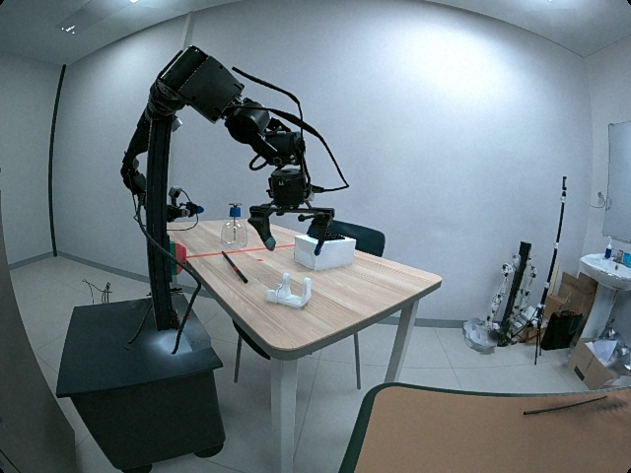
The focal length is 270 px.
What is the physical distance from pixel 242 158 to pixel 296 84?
64.5cm

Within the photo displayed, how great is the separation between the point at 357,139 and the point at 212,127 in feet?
3.474

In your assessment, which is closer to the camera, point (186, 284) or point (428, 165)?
point (428, 165)

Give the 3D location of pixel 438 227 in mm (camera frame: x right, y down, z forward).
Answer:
(827, -63, 1689)

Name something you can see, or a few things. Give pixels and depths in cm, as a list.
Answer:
- clear flask (235, 234): 87.2 cm
- white box (327, 256): 76.5 cm

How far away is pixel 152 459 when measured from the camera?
0.529 m

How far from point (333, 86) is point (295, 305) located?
62.76 inches

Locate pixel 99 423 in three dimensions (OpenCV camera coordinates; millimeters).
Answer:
(-574, 496, 424)

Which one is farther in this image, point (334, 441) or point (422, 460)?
point (334, 441)

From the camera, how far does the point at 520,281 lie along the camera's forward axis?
149.6 cm

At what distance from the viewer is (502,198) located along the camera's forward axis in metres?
1.574

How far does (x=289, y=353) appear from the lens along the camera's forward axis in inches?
15.13

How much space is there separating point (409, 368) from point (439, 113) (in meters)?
1.610

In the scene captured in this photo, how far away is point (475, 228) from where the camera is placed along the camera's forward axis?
164.6 cm

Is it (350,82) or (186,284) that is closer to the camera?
(350,82)

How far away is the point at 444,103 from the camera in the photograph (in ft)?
4.995

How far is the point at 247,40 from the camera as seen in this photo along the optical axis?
1620 millimetres

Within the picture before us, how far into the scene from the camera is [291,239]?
44.24 inches
